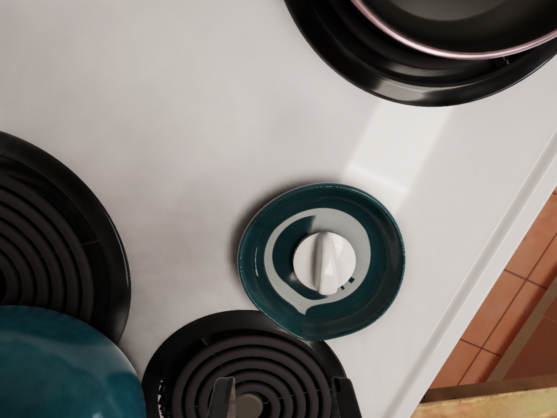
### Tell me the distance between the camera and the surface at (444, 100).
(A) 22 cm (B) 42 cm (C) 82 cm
(A) 22 cm

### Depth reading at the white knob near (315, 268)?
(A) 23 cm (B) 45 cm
(A) 23 cm

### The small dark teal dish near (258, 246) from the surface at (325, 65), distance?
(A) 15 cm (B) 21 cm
(A) 15 cm

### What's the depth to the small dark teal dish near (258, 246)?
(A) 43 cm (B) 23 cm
(B) 23 cm

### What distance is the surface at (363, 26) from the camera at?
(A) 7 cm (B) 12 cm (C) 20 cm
(C) 20 cm

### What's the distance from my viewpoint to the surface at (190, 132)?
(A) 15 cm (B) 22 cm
(B) 22 cm

